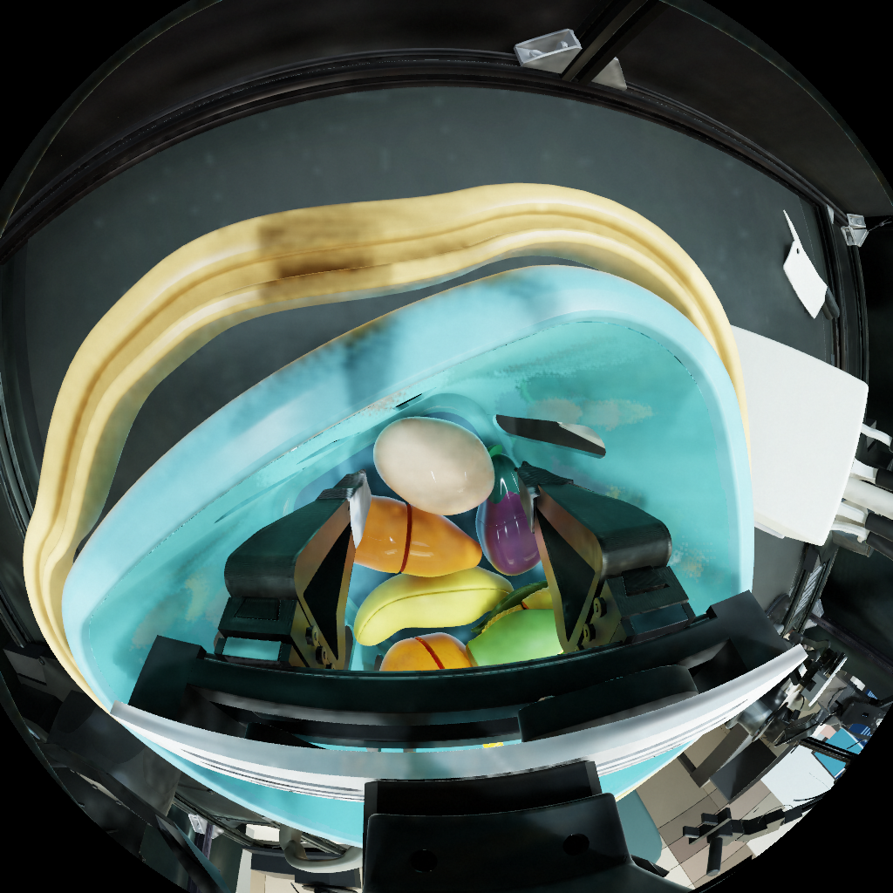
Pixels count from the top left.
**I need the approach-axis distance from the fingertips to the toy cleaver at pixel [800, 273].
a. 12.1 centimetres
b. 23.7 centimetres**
a.

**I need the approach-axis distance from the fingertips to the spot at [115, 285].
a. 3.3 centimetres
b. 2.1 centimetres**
a.

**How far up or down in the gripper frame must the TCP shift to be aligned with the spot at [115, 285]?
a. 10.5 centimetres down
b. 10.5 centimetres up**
b.

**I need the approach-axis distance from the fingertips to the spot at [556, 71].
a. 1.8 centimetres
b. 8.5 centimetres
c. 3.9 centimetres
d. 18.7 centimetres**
b.

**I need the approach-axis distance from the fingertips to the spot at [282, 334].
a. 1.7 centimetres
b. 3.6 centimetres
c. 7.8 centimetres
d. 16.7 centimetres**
b.

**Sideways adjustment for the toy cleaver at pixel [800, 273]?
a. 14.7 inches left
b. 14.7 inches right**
b.

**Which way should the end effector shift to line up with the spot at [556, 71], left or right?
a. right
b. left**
a.

